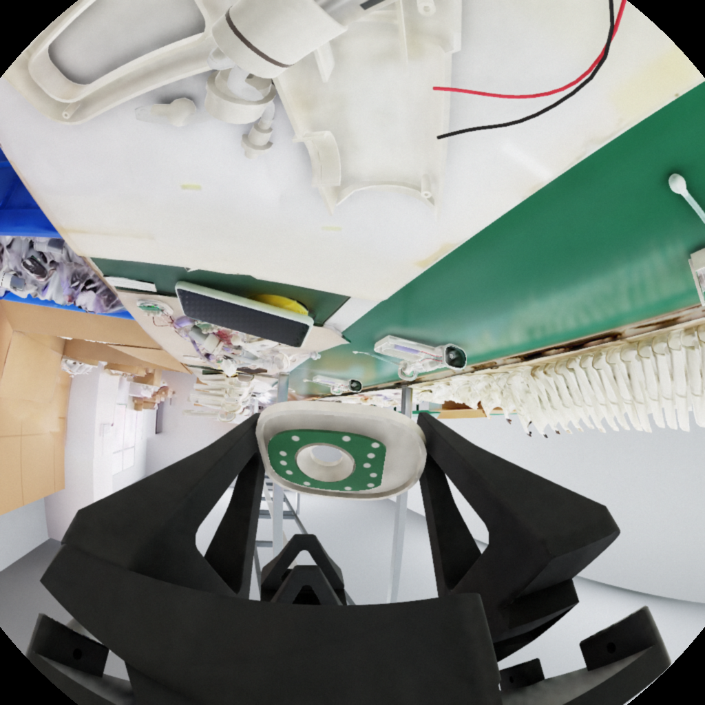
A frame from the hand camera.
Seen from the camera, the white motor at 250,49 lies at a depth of 46 millimeters.
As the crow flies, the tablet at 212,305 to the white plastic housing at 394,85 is 299 millimeters.
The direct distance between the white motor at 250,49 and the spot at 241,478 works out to 126 millimeters.
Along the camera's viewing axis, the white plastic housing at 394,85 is 90 millimeters out.
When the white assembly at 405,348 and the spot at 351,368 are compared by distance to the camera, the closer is the white assembly at 405,348.
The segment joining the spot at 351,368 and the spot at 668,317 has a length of 827 millimeters.
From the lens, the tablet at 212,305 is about 325 millimeters away.
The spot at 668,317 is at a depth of 308 millimeters.
